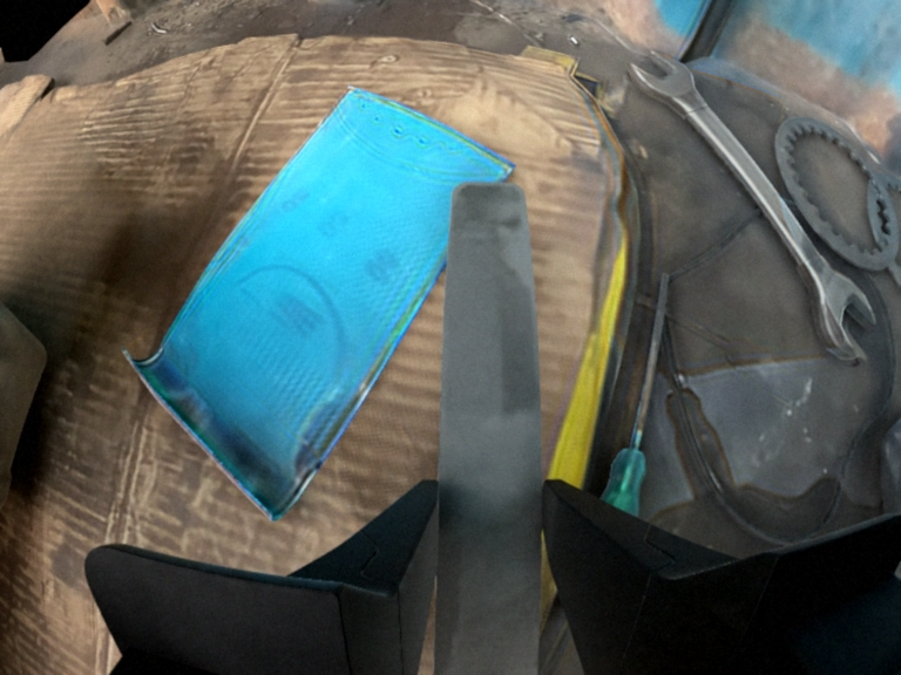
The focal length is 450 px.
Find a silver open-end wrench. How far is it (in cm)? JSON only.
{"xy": [673, 90], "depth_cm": 21.7}
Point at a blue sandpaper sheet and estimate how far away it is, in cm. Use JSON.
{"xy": [246, 384], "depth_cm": 16.0}
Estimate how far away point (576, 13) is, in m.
0.245
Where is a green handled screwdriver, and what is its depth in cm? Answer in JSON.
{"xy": [622, 490], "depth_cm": 14.9}
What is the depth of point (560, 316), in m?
0.162
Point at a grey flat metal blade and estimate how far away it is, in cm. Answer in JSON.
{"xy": [479, 479], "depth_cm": 10.6}
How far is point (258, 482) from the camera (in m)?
0.149
